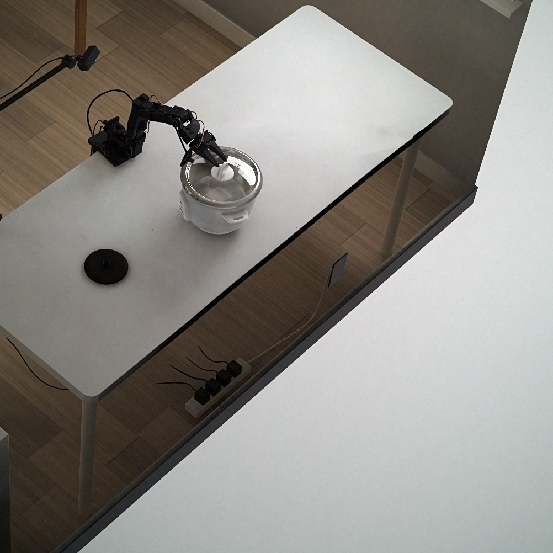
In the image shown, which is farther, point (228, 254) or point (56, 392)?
point (56, 392)

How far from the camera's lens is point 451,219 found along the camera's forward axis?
5.73 metres

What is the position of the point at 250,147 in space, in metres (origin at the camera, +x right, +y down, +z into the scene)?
(-0.078, -0.386, 4.864)

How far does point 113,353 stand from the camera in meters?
4.34

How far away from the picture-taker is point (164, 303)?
14.635ft

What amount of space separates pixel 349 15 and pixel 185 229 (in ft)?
4.62

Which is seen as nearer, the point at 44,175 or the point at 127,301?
the point at 127,301

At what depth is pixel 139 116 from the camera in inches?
179.65

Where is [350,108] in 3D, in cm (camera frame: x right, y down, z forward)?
(22.6, -51.6, 501.4)

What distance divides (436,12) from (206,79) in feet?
2.87

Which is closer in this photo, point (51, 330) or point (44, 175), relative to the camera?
point (51, 330)

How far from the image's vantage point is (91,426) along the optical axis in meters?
4.48

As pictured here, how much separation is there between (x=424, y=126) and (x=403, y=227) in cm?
77.3

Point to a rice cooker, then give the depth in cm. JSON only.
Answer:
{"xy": [193, 208], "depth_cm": 453.1}

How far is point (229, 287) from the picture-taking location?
14.852ft

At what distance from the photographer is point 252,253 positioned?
4609 millimetres

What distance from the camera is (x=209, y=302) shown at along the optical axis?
448.1 centimetres

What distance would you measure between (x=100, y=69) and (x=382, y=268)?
4.491 feet
